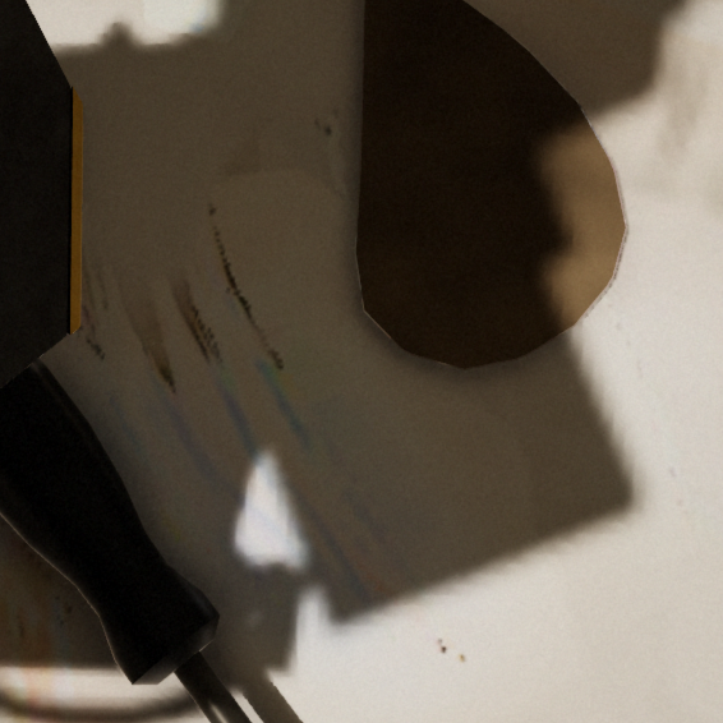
### What is the distance between the camera and the dark brown teardrop panel seen at (449, 196) (millimetres)?
198 millimetres.

### Find the distance between the black handled screwdriver seen at (74, 509) and the camera. [millimetres]
182 millimetres.

### Does pixel (525, 553) lie beyond 100 millimetres of the camera? Answer yes or no.
Yes.

### From this vantage point, how far off is pixel (721, 540) (millimetres)?
186 millimetres.

### distance camera pixel (78, 91)
[millimetres]
214 millimetres.

### What's the camera depth reading for pixel (18, 30) (millimetres)?
113 millimetres.

